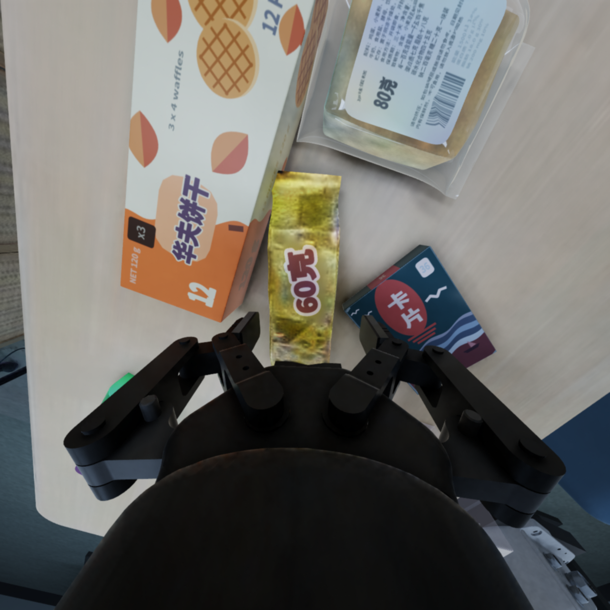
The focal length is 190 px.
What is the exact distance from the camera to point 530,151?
15.8 centimetres

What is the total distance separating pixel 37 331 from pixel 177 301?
0.812 ft

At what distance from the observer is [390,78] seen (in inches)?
4.26

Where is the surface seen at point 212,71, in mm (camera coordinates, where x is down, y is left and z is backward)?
(-133, 53, -109)

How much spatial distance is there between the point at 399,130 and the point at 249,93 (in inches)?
3.62

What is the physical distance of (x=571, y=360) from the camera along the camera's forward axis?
0.23 meters

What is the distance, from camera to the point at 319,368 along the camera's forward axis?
85mm

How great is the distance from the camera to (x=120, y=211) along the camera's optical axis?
18.7 cm

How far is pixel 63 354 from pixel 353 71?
16.69 inches

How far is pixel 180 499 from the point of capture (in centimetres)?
2.5

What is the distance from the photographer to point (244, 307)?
21.8 cm

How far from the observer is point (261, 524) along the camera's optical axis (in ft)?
0.07

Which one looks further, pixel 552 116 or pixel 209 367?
pixel 552 116

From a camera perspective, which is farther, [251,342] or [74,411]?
[74,411]

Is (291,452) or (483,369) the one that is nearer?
(291,452)

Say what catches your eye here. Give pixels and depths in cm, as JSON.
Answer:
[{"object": "gold snack packet", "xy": [300, 324], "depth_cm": 17.2}]

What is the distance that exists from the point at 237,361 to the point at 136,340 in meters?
0.24

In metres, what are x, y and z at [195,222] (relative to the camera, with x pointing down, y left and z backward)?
(-0.060, 0.079, -0.137)
